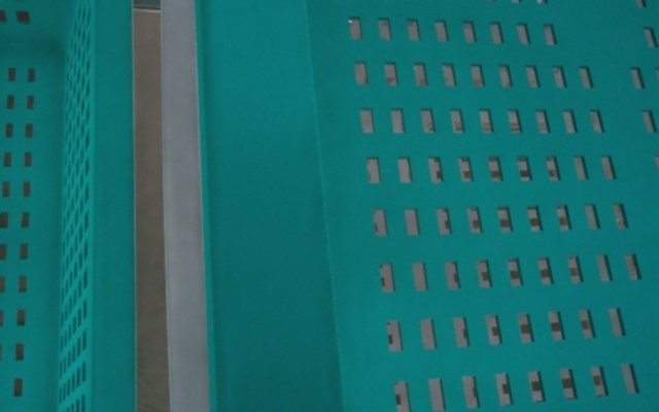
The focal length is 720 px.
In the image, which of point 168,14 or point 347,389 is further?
point 168,14

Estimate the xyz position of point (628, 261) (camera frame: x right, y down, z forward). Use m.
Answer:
(0.168, 0.031, 0.407)

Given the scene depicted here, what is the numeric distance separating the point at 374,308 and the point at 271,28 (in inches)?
4.36

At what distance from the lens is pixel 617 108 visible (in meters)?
0.224

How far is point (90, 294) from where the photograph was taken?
0.787 feet

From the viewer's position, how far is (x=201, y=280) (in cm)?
24.2

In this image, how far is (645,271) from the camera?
20.5 cm

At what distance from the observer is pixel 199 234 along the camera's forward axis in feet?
0.812

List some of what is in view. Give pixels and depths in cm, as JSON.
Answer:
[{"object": "green basket", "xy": [266, 143], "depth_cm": 8.2}]

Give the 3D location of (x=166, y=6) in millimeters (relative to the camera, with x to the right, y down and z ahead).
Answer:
(-62, -75, 274)

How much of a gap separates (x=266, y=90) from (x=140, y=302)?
275mm

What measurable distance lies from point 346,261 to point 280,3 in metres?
0.107

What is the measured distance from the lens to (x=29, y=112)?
356mm

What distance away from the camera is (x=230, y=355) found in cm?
7.2

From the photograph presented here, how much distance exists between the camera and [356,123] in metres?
0.204

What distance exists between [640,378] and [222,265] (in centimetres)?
15.6

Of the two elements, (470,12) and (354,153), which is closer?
(354,153)
